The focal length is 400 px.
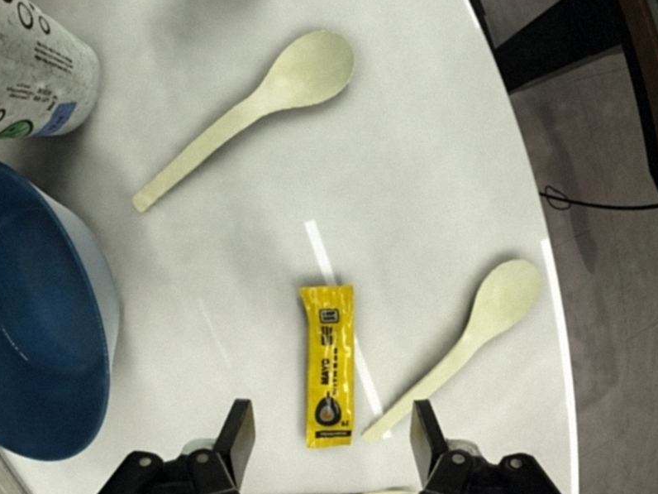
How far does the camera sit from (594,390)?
3.856 feet

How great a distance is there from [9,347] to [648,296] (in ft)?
5.382

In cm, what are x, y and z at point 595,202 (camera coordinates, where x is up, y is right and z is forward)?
(14.0, 83.1, 105.8)

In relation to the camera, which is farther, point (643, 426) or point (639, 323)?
point (643, 426)

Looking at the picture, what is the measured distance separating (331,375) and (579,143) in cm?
117.6

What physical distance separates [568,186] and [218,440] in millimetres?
1222

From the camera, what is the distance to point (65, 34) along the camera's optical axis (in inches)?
6.16

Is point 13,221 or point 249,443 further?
point 13,221

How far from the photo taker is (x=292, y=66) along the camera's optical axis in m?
0.196

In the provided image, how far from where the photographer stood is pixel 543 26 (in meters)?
0.542

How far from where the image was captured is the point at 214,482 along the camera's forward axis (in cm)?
10.2

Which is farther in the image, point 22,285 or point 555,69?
point 555,69

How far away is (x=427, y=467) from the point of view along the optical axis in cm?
12.2

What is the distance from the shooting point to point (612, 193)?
1.052m

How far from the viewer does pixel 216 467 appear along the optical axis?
10.8 cm

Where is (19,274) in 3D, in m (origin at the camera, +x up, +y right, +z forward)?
(-0.018, -0.209, 0.215)

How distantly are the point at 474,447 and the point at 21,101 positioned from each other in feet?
0.761
